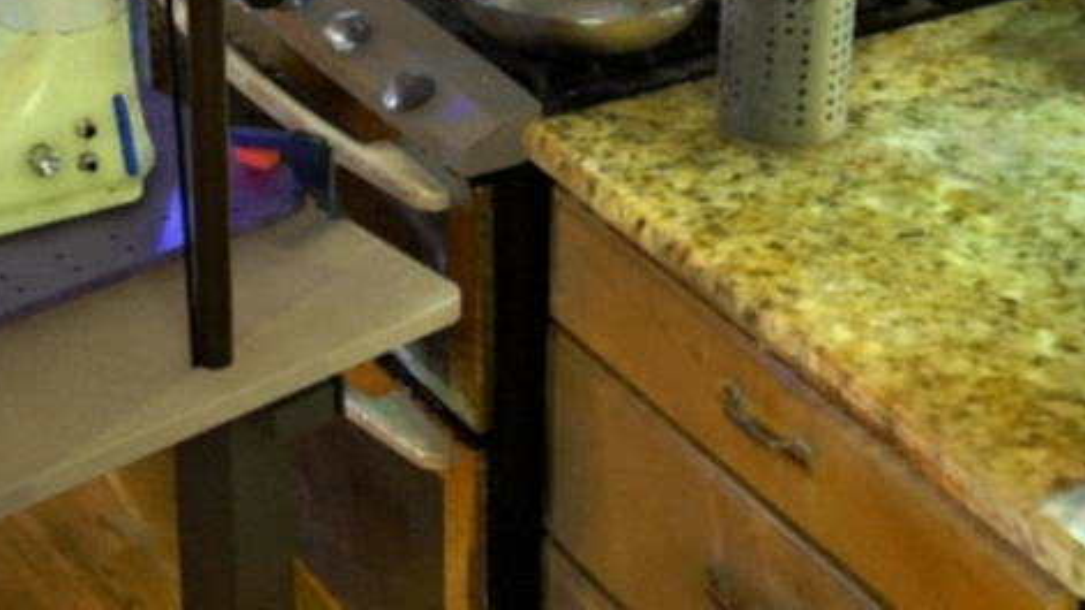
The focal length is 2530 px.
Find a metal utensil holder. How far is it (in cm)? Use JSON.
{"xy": [830, 54], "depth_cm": 226.4}
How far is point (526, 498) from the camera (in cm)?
253.9
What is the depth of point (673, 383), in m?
2.221
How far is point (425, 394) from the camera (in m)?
2.548
